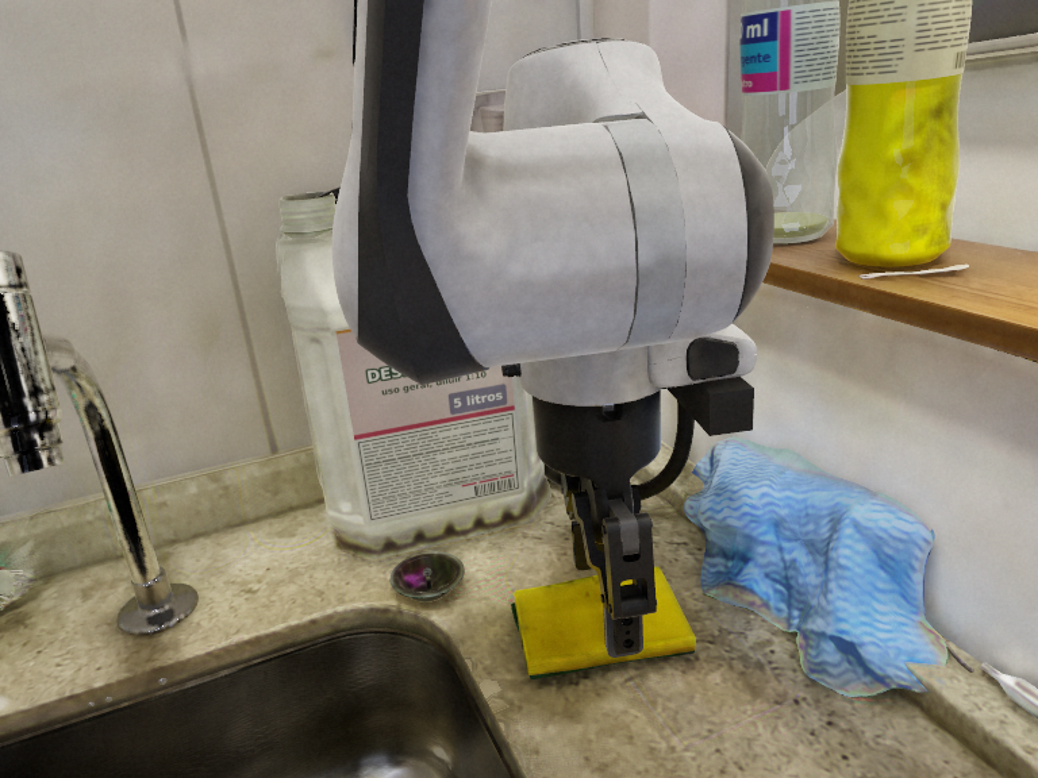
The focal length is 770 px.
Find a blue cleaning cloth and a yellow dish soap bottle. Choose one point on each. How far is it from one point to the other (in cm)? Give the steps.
Blue cleaning cloth: at (764, 508), depth ≈ 53.9 cm
Yellow dish soap bottle: at (898, 118), depth ≈ 42.7 cm
Offset in the image plane ≈ 23.6 cm
Depth offset = 53.9 − 42.7 = 11.2 cm
Total distance = √(offset in the image plane² + depth offset²) = √(23.6² + 11.2²) = 26.1 cm
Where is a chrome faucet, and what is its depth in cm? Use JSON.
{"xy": [26, 438], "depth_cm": 36.7}
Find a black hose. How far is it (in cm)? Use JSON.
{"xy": [657, 484], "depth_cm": 61.7}
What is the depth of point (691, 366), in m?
0.420
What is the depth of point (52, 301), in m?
0.590
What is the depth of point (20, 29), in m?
0.529
